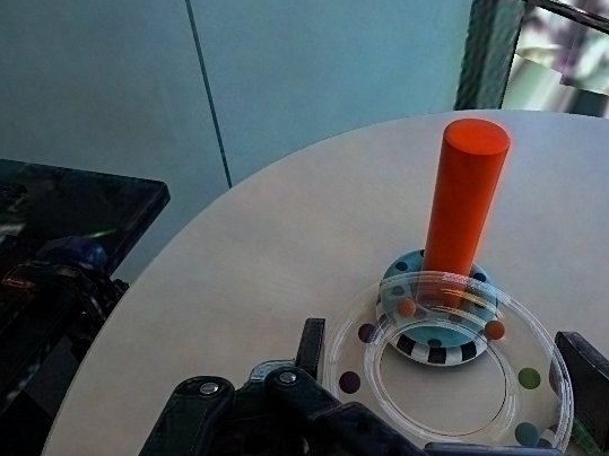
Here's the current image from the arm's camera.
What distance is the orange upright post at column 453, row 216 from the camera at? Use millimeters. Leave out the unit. 288
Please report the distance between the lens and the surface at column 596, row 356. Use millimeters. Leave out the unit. 129
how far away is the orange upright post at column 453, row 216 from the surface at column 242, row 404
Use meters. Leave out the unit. 0.216
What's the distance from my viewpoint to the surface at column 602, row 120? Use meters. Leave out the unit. 0.625
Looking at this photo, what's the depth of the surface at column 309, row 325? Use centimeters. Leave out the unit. 14.9
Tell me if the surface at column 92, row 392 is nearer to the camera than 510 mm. Yes.
